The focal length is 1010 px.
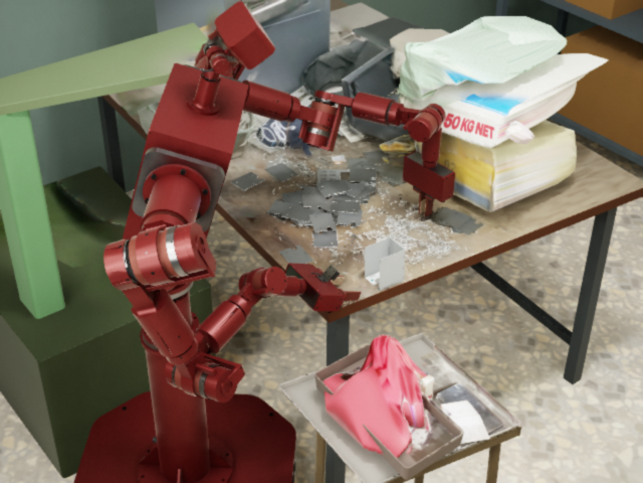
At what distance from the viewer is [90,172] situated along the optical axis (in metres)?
3.417

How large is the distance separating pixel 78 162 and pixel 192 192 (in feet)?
7.165

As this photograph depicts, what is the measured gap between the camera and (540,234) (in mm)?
2653

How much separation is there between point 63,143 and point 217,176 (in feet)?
6.941

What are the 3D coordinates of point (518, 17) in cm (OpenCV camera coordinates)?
(52.1, -59.0, 267.1)

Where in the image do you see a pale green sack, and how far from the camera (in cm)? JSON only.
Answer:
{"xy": [480, 56], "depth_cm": 249.7}

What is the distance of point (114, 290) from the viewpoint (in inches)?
114.32

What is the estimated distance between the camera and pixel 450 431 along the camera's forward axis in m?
2.234

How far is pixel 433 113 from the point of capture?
2458mm

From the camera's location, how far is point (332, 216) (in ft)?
8.714

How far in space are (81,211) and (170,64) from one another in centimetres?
81.5

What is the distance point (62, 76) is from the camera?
8.333 feet

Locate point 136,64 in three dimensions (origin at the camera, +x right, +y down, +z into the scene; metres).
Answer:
(-0.475, -0.452, 2.597)

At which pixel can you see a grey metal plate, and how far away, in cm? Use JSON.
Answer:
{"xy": [295, 211], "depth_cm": 267.4}

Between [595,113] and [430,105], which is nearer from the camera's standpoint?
[430,105]

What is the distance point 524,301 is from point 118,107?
1.458 metres

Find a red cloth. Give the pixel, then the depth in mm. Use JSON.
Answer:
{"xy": [384, 390], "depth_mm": 2241}

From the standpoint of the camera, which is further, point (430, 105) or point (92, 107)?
point (92, 107)

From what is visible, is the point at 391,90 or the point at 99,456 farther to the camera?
the point at 391,90

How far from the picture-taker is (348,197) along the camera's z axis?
8.986 ft

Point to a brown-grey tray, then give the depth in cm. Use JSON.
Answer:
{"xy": [445, 427], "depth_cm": 224.6}
